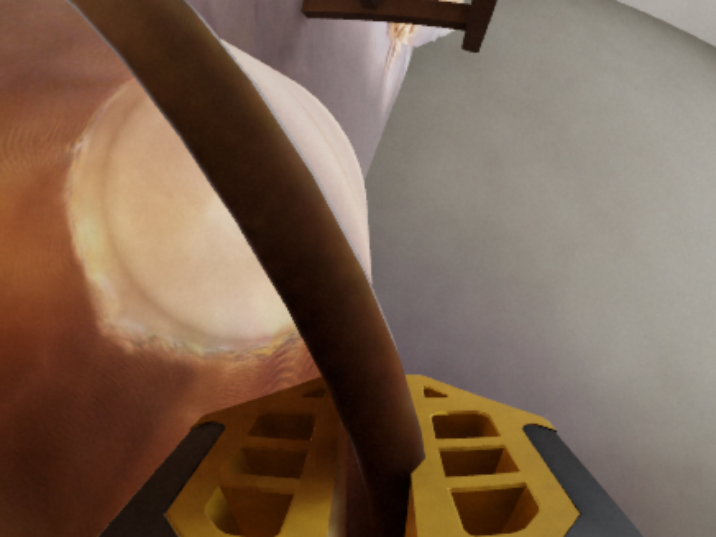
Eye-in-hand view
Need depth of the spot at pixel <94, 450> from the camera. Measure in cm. 19.7 centimeters
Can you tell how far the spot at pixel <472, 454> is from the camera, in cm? 6.1 centimeters
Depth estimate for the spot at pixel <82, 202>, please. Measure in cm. 25.8 centimeters
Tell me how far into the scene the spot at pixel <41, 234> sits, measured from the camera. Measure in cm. 22.3 centimeters
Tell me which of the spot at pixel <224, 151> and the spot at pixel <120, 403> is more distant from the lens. The spot at pixel <120, 403>
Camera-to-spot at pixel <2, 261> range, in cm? 19.2 centimeters
